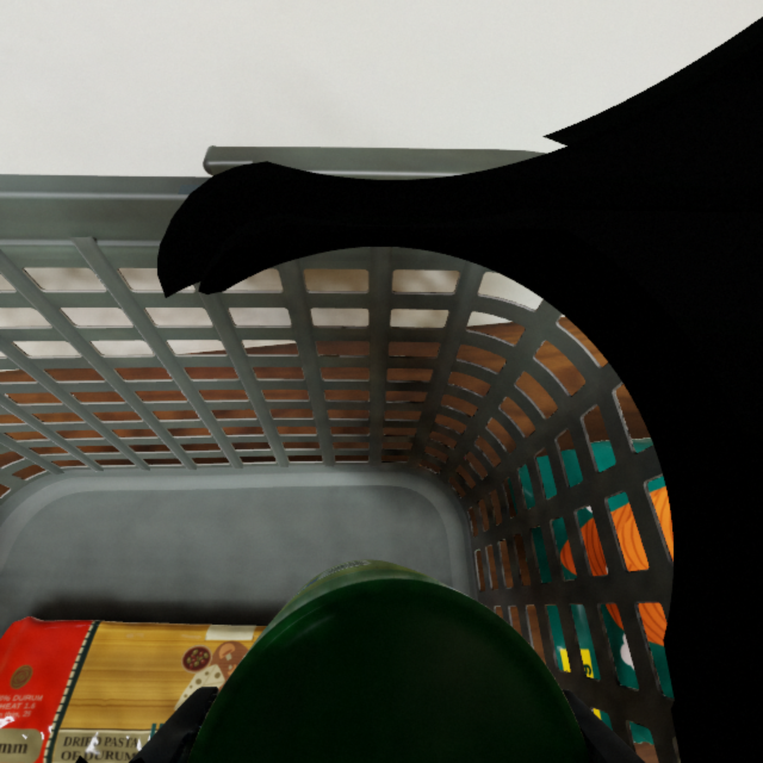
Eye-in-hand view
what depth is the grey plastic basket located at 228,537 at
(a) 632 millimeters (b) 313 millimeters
b
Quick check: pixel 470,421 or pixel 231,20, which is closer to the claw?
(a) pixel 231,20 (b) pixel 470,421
b
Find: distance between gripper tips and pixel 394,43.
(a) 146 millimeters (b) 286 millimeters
b
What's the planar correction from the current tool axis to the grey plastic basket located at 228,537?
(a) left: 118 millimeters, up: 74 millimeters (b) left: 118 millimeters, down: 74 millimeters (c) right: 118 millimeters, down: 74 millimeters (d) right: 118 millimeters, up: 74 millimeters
b
